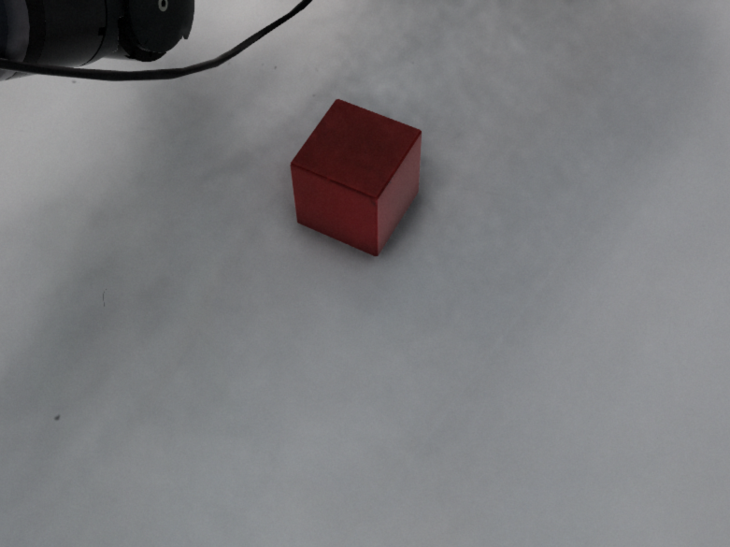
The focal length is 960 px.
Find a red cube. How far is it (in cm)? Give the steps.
Location: (382, 160)
Edge pixels: (328, 236), (381, 115)
Apparent size = √((381 − 328)² + (236 − 115)²) = 132 px
Actual size ≈ 6.9 cm
Distance from the camera = focal length × actual size / apparent size = 960 × 6.9 / 132 = 50.2 cm
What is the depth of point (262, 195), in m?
0.537
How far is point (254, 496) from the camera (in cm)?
44.9
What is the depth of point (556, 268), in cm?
49.7
